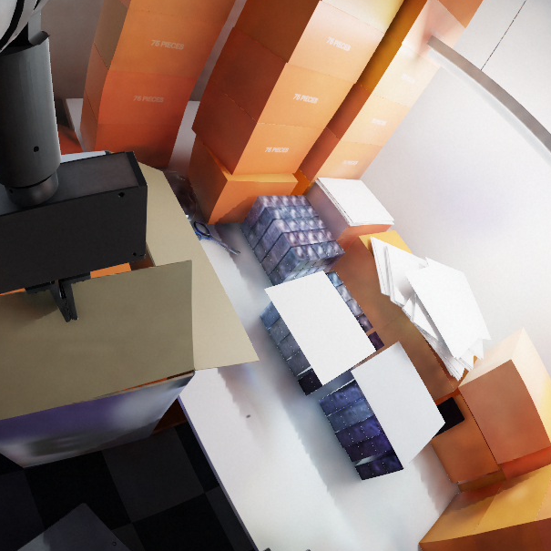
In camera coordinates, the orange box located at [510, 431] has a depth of 72.5 centimeters.
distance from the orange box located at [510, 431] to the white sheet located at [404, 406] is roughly 32.4 centimeters
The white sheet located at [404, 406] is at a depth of 76.2 centimeters.
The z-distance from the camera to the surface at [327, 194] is 105.3 centimeters.
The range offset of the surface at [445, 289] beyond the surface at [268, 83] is 20.6 centimeters.
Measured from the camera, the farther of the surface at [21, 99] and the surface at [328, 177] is the surface at [328, 177].
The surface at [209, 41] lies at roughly 75.5 centimeters from the camera.
